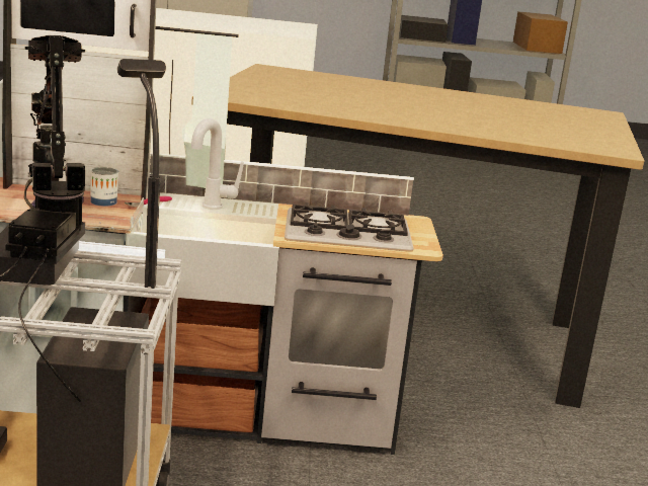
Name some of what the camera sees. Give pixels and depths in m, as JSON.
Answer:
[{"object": "soup can", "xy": [109, 189], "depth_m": 2.255}, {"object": "tap spout", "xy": [198, 142], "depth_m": 2.205}]

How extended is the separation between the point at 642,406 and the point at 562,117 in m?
0.853

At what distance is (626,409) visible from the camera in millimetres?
2689

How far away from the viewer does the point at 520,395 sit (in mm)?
2707

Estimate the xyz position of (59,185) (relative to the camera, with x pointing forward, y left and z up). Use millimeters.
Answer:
(1902, 520, 112)

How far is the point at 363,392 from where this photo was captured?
2.263m

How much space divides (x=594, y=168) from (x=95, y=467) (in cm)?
143.6

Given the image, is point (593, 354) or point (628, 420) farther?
point (593, 354)

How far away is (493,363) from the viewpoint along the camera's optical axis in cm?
287.8

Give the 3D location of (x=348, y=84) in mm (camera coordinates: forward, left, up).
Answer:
(2990, -77, 490)

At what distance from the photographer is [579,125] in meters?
2.746

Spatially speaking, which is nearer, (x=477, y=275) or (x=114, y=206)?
(x=114, y=206)

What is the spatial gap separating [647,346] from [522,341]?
0.416 metres

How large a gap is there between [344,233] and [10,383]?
2.848ft

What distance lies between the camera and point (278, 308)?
220.9 centimetres

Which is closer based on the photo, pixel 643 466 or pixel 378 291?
pixel 378 291

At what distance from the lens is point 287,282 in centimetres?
218.8

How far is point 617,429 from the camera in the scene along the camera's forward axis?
101.40 inches
